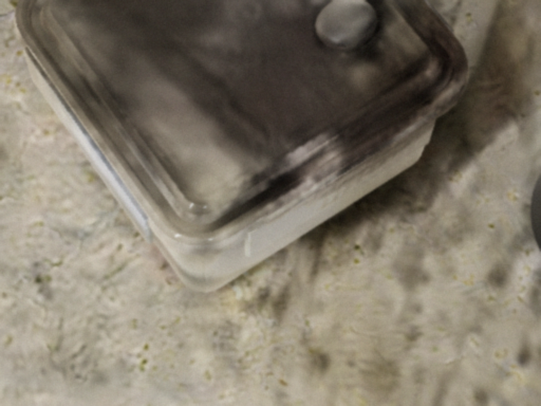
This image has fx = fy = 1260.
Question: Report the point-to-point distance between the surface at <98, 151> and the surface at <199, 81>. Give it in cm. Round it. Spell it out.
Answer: four centimetres

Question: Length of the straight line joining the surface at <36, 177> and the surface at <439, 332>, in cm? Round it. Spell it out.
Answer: sixteen centimetres

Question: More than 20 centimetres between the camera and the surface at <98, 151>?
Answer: yes

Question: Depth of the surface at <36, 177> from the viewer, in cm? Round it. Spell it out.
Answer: forty-eight centimetres

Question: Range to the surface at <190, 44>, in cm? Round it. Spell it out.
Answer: forty-two centimetres

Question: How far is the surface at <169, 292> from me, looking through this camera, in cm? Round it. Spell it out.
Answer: forty-six centimetres

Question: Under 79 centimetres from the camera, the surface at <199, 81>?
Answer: yes

